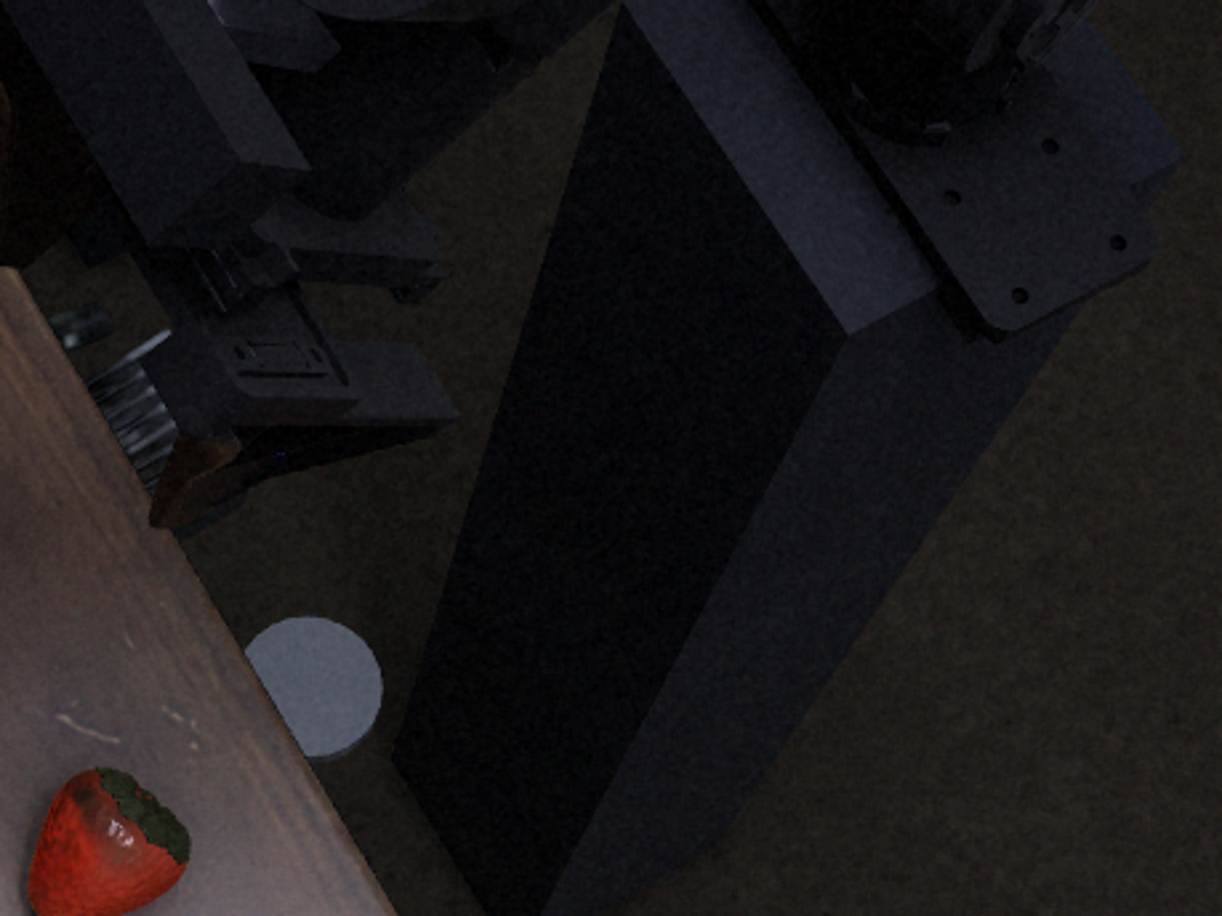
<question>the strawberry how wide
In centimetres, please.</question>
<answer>~5.0 centimetres</answer>
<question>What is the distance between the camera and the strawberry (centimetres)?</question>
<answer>~92.9 centimetres</answer>
